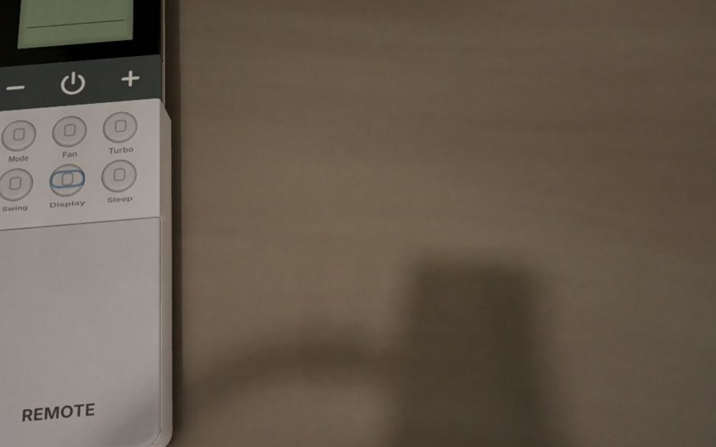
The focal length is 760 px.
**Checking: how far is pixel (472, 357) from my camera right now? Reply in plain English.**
I'd estimate 0.222 meters.

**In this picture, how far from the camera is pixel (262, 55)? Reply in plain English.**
Pixel (262, 55) sits about 0.258 meters away.

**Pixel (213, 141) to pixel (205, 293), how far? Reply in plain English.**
roughly 0.051 meters

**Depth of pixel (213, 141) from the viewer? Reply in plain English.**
Pixel (213, 141) sits about 0.247 meters away.

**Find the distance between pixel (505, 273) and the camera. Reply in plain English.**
Maybe 0.231 meters.

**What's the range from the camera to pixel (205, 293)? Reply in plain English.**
That's 0.230 meters.

